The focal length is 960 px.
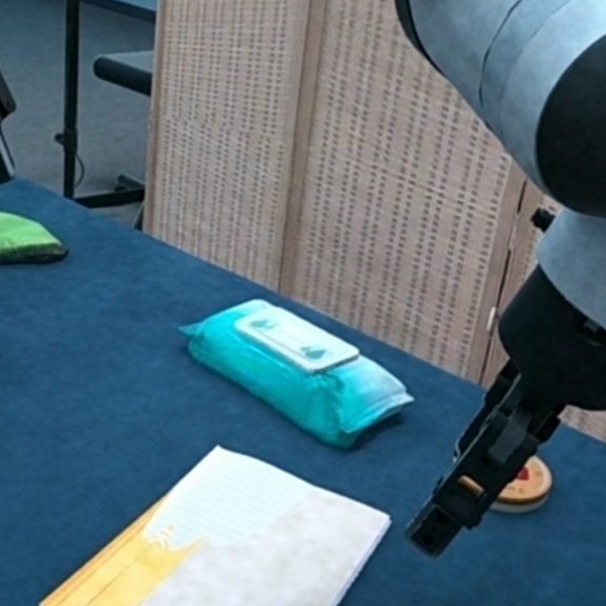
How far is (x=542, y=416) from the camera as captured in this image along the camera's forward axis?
472 mm

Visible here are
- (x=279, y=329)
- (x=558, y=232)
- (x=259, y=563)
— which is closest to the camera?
(x=558, y=232)

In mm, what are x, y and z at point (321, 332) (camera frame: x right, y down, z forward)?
(17, 27, 867)

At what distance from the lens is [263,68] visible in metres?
1.71

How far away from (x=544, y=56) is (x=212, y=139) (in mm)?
1575

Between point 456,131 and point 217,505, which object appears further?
point 456,131

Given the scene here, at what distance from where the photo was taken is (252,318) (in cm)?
87.6

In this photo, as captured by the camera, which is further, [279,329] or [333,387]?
[279,329]

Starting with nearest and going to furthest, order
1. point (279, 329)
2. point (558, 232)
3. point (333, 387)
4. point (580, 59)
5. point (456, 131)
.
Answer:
1. point (580, 59)
2. point (558, 232)
3. point (333, 387)
4. point (279, 329)
5. point (456, 131)

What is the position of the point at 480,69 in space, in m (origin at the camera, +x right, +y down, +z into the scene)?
(0.071, -0.093, 0.380)

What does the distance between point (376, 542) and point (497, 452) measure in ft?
0.85

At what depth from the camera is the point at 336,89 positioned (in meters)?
1.57

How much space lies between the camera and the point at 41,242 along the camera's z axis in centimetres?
105.4

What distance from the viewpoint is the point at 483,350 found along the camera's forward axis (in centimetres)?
142.7

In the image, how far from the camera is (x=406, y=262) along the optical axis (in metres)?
1.52

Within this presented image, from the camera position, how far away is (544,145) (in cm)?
34.9

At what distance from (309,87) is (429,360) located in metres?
0.50

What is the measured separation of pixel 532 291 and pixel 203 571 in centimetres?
30.3

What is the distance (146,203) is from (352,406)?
1397mm

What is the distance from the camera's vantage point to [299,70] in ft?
5.32

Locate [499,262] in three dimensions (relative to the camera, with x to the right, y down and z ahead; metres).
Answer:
(0.283, -0.058, 1.372)

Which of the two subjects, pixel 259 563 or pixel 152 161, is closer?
pixel 259 563

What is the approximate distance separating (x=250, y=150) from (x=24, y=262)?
31.96 inches
